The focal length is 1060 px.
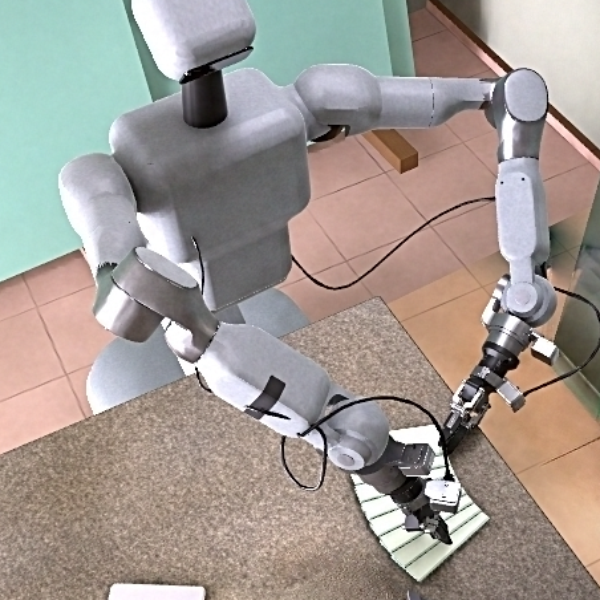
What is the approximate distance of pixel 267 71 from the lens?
3.244m

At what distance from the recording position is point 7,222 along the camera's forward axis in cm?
305.1

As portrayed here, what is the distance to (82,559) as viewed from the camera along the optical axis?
1.712 meters

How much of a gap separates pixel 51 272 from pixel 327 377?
191.8 cm

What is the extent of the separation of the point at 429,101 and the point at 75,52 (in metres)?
1.409

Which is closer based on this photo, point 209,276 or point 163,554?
point 163,554

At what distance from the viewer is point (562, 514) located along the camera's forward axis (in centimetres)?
251.9

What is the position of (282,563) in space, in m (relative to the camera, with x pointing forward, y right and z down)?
(1.676, -0.029, 0.419)

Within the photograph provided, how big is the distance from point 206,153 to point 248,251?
0.827ft

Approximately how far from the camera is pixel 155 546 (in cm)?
171.7

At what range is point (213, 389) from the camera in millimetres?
1448

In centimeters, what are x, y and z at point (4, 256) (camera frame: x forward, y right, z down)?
(309.6, -85.5, -12.4)

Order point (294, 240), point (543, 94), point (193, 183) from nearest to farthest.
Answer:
point (193, 183)
point (543, 94)
point (294, 240)

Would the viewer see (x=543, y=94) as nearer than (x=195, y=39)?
No

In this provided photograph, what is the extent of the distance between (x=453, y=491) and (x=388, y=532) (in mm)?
181

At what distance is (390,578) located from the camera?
1.643m

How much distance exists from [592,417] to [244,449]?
1215 mm

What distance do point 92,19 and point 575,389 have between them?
162.5 centimetres

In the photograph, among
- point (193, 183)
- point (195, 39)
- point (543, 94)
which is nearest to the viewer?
point (195, 39)

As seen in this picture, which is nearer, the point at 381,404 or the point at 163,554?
the point at 163,554

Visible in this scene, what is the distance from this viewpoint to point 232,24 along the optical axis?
152.6 cm

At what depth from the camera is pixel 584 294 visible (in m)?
2.658

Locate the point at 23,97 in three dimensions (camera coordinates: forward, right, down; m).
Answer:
(2.906, -0.748, -0.547)
